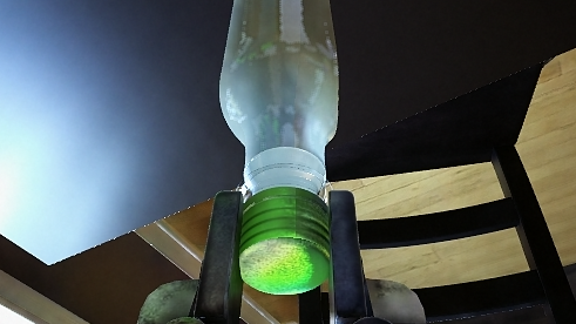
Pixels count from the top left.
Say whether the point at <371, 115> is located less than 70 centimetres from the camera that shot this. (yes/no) Yes
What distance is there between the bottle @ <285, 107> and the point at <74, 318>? Estimated: 132.0 centimetres.
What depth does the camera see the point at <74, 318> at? Somewhere near 128.5 centimetres.
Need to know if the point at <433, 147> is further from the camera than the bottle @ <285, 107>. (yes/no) Yes
